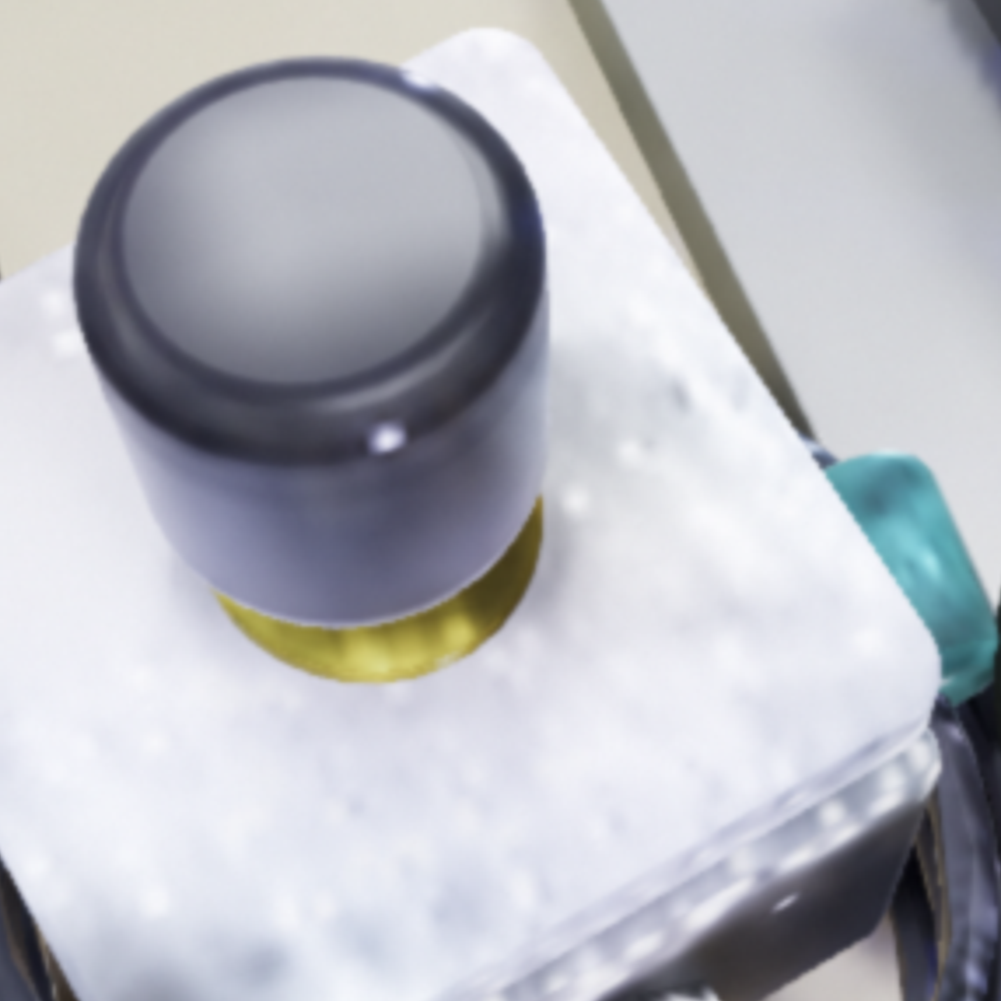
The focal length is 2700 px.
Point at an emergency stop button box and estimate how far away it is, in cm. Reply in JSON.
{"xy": [509, 771], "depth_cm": 22.1}
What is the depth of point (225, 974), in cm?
21.5
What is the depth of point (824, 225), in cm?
35.3
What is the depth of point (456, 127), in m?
0.190
